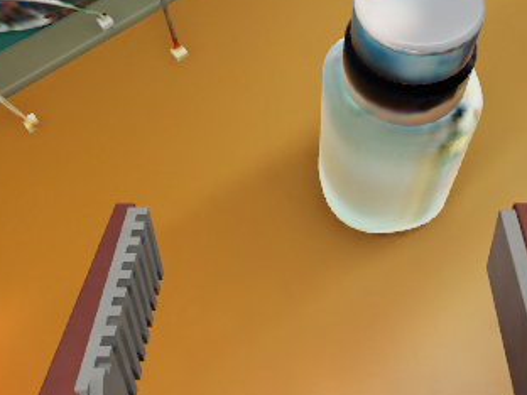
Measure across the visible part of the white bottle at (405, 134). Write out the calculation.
Physical span ≈ 5.7 cm
Edges: (321, 118), (467, 147)
Span in the image = √((467 − 321)² + (147 − 118)²) = 149 px
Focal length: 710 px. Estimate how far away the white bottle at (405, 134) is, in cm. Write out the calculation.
Depth = focal length × physical span / span in the image = 710 × 5.7 / 149 = 27.2 cm
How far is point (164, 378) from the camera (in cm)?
28.4
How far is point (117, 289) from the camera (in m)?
0.12
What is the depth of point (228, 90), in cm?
35.3
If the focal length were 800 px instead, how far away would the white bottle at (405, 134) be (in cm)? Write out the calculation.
Depth = focal length × physical span / span in the image = 800 × 5.7 / 149 = 30.6 cm
